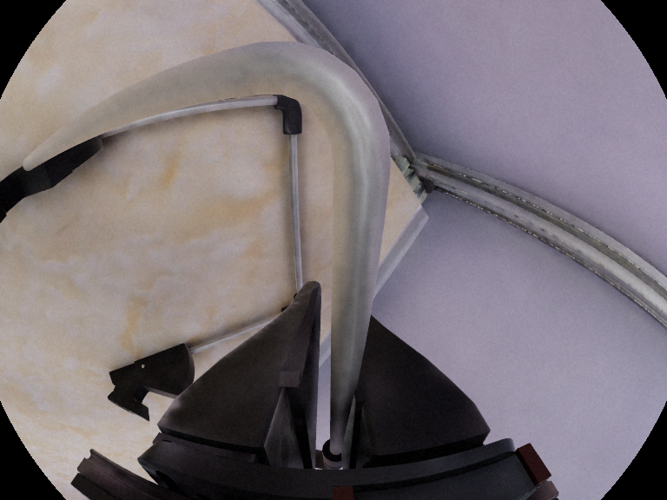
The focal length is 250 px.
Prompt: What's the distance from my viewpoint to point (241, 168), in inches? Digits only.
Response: 5.0

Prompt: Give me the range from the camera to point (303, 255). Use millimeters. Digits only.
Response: 184

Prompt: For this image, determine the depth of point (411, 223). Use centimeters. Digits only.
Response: 25.2

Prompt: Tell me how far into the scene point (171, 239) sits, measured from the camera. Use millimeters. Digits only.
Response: 119

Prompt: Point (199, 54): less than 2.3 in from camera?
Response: Nope.

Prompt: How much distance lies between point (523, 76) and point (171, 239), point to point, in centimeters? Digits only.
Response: 22.5

